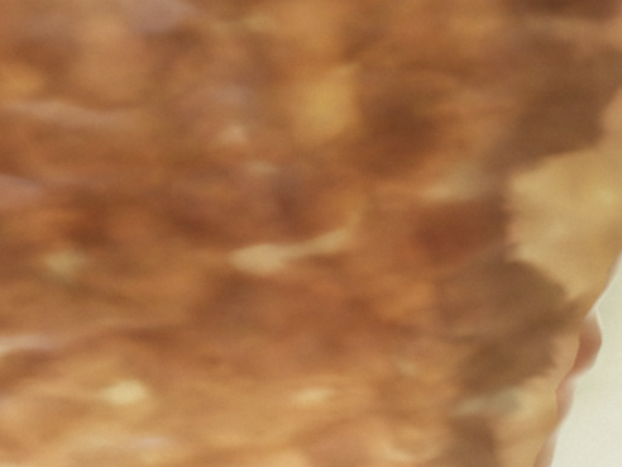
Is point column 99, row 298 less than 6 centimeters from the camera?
no
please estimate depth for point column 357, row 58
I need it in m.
0.090
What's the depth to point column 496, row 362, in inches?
4.1
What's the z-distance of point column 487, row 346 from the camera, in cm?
10.3
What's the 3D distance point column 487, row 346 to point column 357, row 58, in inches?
1.0
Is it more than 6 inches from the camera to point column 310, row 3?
no
